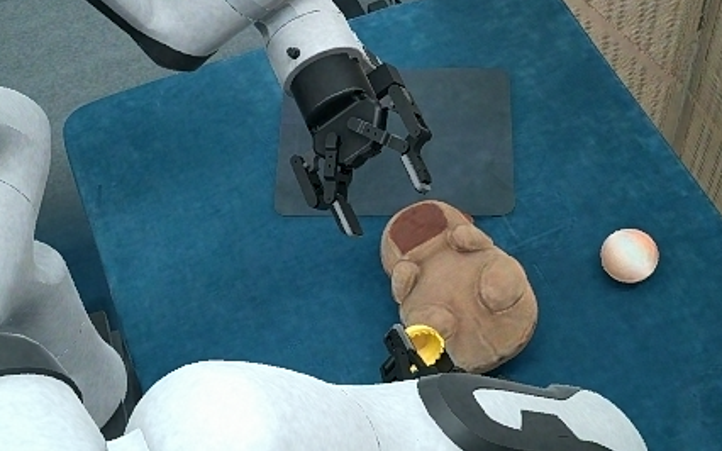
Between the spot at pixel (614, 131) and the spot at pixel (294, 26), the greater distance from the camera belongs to the spot at pixel (614, 131).
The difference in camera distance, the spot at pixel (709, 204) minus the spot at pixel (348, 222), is 0.3 m.
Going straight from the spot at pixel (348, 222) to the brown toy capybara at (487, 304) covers 0.2 m.
